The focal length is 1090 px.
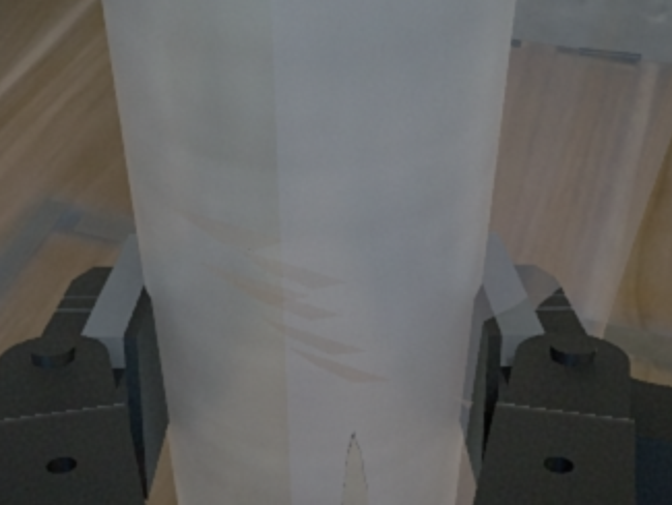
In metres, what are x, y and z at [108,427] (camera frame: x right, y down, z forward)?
(-0.020, 0.015, 0.095)

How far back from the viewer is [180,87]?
104 millimetres

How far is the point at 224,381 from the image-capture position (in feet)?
0.43

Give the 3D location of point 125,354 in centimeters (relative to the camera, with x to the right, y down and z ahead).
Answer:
(-2.4, 1.2, 12.6)

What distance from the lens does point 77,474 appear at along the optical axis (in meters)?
0.09

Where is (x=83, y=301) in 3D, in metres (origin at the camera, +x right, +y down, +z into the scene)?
(-0.034, 0.006, 0.144)

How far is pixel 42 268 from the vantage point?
0.50 m

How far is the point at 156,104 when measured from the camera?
0.11 m

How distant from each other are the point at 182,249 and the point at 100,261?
0.40 metres

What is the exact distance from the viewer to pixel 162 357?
141 mm

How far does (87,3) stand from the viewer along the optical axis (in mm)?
680

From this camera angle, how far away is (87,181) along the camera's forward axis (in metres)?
0.55

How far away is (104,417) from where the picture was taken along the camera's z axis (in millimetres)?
96
